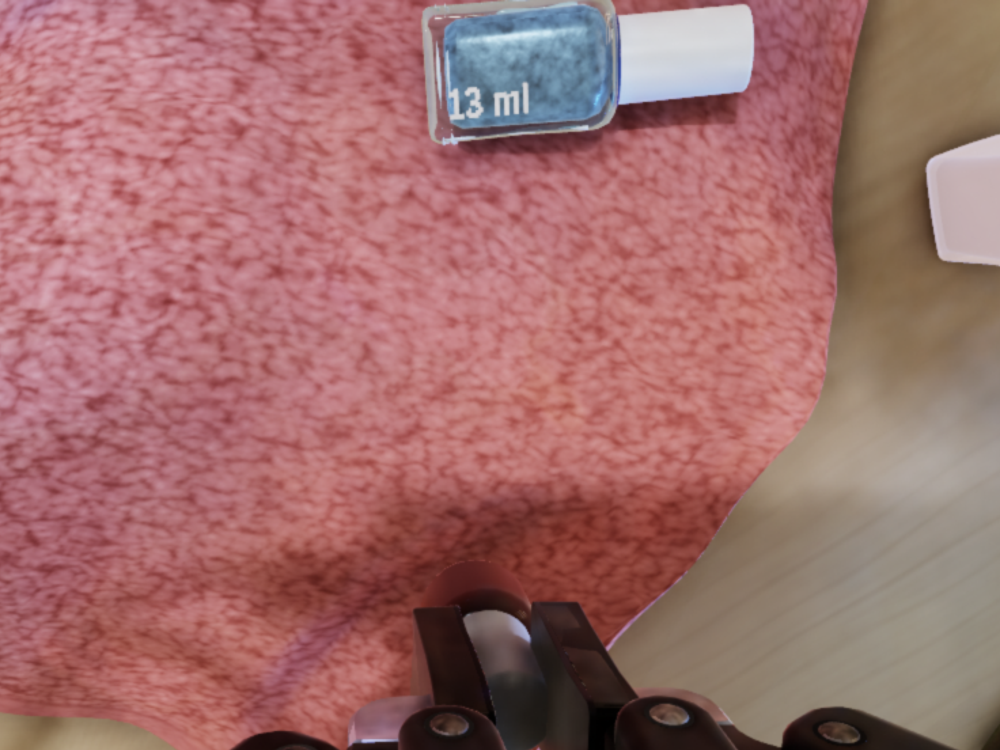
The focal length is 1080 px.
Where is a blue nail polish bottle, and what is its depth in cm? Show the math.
Position in the image: (568, 42)
Opposite edges: (425, 75), (620, 63)
Size in pixels = sqrt((620 - 425)**2 + (75 - 63)**2) = 195 px
Real size ~ 4.1 cm
Distance = focal length * real size / size in pixels = 1080 * 4.1 / 195 = 22.7 cm
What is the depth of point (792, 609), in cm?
30.7
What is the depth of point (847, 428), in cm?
29.2
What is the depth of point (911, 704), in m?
0.32
